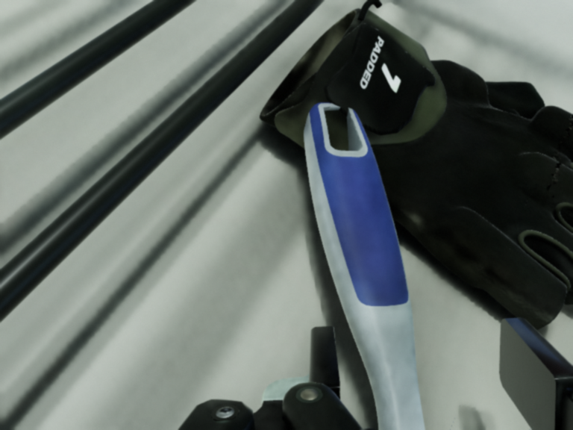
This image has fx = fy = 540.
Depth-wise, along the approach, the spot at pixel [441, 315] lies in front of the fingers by 42mm.
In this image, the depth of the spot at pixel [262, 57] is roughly 209mm.
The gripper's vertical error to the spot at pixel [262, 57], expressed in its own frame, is 93mm up.
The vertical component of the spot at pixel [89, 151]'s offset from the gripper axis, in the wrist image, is 57mm up.
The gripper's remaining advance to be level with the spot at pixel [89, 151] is 56mm.
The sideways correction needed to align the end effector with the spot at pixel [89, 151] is 121mm to the left.
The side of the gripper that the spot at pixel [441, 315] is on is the right.
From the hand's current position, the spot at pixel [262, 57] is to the left.
